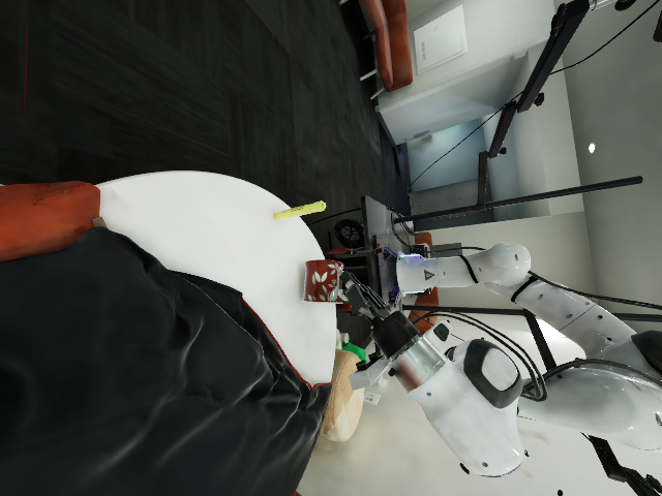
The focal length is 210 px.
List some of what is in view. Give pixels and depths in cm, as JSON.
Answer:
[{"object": "mug", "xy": [318, 290], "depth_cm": 43.9}]

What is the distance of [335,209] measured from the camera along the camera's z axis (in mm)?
2237

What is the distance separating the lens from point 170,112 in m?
0.916

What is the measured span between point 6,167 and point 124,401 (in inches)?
33.62

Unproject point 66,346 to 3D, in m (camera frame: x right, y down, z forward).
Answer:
(-0.212, 0.079, 0.167)

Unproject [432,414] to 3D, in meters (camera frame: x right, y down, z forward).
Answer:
(0.148, 0.243, 0.301)

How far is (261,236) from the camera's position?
0.396m

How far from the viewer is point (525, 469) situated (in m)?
0.971

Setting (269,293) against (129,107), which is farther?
(129,107)

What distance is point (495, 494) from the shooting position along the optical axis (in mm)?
884

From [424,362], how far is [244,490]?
33.2cm

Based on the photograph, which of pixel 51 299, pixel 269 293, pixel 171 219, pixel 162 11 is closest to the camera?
pixel 51 299

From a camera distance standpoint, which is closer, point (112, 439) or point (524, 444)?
point (112, 439)

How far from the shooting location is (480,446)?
26.6 cm

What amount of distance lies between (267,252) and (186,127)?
97.6cm

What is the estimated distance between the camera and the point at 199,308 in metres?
0.243

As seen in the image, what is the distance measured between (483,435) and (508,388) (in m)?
0.078

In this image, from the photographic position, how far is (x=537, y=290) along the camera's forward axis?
0.596m
